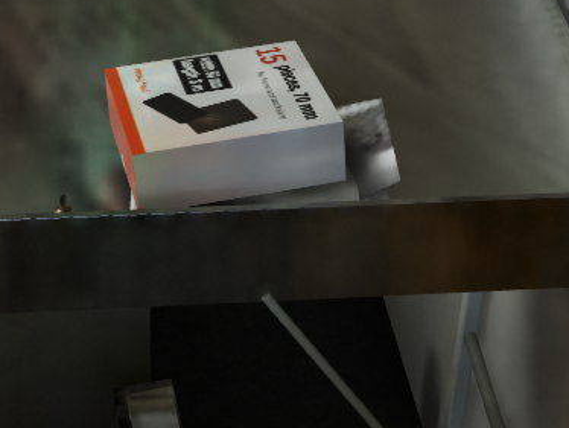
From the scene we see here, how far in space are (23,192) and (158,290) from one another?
155mm

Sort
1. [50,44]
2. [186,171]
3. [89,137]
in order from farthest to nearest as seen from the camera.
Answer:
[50,44]
[89,137]
[186,171]

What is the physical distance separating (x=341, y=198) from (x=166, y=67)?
193 mm

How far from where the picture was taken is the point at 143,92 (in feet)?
4.443

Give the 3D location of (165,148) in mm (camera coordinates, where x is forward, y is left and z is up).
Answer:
(1266, 88, 48)

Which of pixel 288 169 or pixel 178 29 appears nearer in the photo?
pixel 288 169

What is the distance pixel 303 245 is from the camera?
1295 mm

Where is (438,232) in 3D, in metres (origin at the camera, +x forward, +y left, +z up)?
(1.303, -0.117, -0.014)

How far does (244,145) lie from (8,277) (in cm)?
20.2

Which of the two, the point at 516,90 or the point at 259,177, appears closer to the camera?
the point at 259,177

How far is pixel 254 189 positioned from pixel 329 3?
0.384 metres

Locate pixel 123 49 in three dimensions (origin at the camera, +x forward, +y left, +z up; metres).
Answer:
(1.550, 0.146, 0.149)

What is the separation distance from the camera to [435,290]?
1339 millimetres

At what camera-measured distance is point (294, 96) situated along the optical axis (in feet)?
4.363

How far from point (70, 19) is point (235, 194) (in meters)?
0.371

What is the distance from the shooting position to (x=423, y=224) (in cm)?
129.6

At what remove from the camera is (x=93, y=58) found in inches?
60.45

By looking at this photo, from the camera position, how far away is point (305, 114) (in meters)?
1.301

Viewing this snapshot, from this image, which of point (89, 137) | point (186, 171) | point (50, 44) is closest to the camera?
point (186, 171)

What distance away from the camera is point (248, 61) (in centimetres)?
139.3

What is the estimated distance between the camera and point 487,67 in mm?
1554

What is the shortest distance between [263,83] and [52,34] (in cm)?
29.3

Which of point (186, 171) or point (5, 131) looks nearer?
point (186, 171)
